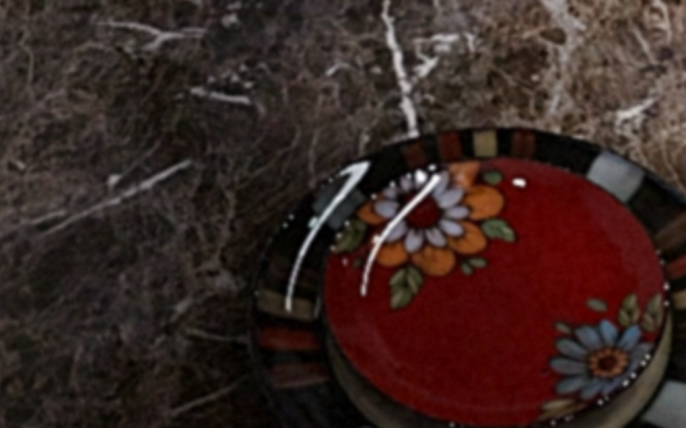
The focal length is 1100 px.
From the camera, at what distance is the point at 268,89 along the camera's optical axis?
64.7 cm

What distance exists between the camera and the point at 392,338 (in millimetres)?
501

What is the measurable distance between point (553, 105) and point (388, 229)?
0.14m

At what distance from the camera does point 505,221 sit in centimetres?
54.3

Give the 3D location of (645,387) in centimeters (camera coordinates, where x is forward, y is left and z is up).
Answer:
(47.4, -13.2, -7.6)

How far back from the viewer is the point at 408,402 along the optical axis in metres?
0.47

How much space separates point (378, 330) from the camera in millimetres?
504

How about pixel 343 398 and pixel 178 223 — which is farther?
pixel 178 223

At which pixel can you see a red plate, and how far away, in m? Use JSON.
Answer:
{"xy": [534, 293], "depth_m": 0.511}

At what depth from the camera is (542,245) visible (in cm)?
53.0

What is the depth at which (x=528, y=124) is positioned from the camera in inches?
24.02

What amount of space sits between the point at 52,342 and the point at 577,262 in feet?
0.83

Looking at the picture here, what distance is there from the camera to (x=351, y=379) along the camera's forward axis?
0.49 metres

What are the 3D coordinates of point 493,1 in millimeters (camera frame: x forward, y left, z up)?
(688, -95, 135)

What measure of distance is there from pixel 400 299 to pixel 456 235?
4.7 centimetres
